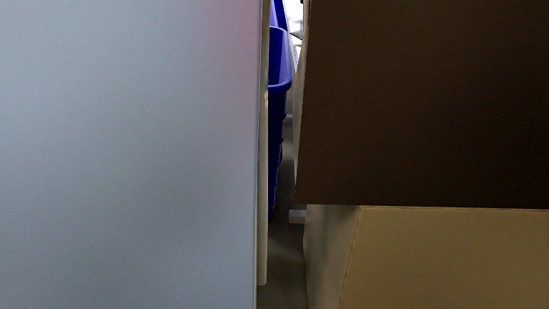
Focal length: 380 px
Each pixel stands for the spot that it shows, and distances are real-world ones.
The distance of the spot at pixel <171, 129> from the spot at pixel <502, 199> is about 51.6 centimetres.
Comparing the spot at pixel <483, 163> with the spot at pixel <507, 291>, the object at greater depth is the spot at pixel <507, 291>.
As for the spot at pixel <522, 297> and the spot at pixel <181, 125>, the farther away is the spot at pixel <522, 297>.
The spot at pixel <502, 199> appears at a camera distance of 59.9 centimetres.
